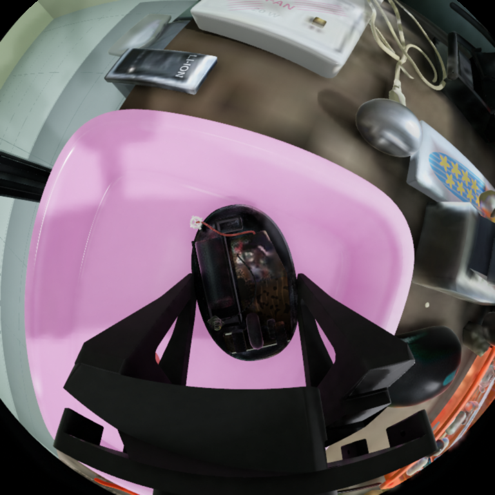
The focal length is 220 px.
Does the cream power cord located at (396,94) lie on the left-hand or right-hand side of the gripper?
Right
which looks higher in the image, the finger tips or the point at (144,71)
The point at (144,71)
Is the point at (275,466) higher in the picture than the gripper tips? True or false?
False
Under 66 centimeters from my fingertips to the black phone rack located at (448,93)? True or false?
True
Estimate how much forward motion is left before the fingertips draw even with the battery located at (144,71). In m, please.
Approximately 0.081 meters
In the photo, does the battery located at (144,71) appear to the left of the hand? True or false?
True
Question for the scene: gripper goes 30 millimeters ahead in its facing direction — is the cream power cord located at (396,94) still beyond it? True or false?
True
